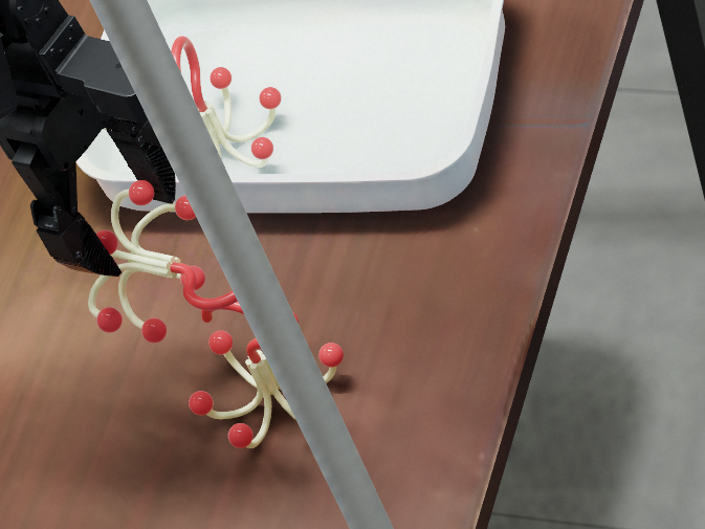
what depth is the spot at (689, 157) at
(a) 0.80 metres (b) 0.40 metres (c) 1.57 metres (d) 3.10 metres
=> (d)
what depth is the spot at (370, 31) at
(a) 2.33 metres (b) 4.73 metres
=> (a)
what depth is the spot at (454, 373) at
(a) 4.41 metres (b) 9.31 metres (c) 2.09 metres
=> (c)
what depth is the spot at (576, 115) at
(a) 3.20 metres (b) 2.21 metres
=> (b)
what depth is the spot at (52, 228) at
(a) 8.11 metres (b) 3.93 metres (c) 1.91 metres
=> (c)
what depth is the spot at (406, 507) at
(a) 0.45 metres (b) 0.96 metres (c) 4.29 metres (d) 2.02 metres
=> (d)
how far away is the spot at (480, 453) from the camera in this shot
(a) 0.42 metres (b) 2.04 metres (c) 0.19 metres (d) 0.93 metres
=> (b)
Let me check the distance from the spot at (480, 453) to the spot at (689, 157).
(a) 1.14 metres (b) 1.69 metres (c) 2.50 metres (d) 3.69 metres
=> (a)
